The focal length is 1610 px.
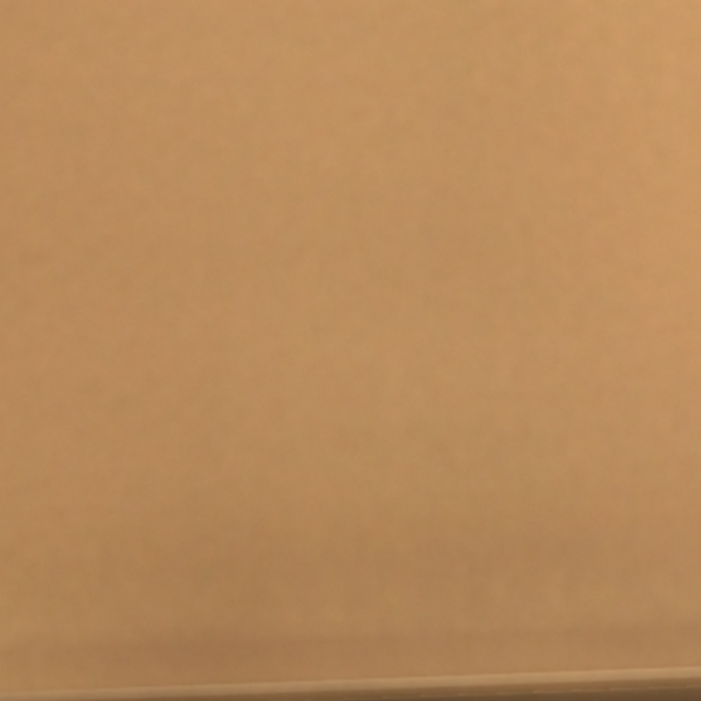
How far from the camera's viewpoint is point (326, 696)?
0.08m

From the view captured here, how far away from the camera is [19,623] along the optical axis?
0.262ft

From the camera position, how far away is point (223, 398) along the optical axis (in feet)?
0.28

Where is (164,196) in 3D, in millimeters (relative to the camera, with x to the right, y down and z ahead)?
(-10, -9, 92)

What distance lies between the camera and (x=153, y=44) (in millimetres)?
98

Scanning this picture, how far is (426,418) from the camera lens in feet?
0.28

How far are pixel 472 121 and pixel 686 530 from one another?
0.03 metres

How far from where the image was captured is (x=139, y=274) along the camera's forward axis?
0.09 metres

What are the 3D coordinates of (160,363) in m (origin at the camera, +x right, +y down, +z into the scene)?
(-0.010, 0.001, 0.087)

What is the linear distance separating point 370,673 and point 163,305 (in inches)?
0.94

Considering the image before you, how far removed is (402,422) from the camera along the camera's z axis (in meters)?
0.09

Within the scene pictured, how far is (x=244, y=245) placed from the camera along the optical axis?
91 millimetres

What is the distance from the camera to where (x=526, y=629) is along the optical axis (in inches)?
3.09

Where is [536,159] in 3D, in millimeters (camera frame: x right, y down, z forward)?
(11, -11, 93)

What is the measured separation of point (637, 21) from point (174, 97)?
28 mm

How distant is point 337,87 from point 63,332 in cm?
2.2
